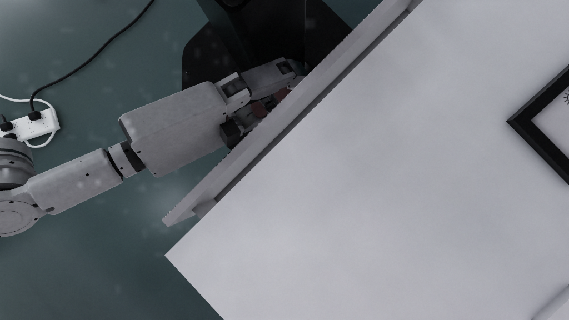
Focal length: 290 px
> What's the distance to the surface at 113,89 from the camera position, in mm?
1198
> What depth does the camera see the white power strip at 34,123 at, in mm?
1182
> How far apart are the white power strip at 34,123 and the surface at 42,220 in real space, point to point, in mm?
397
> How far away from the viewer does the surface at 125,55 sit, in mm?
1198
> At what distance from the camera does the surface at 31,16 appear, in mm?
1226
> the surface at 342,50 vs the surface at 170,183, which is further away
surface at 170,183
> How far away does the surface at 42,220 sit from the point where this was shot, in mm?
1203
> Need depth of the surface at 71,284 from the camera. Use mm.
1189
